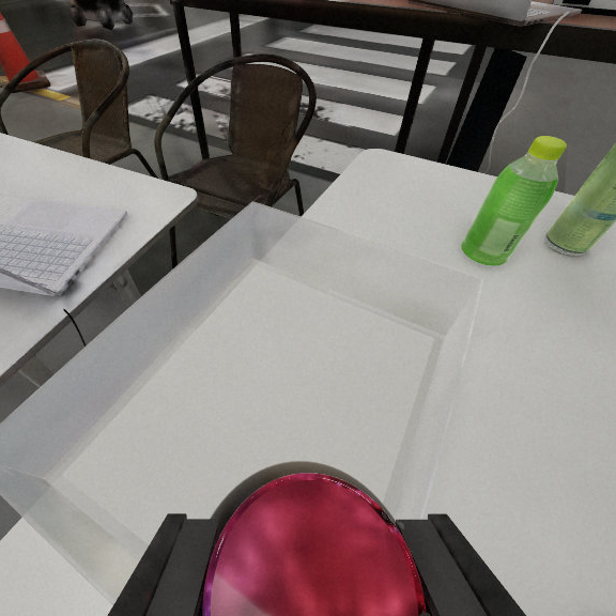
[INFO] camera-nearest of the green bottle seen at (525, 180) and the chair seen at (248, 179): the green bottle
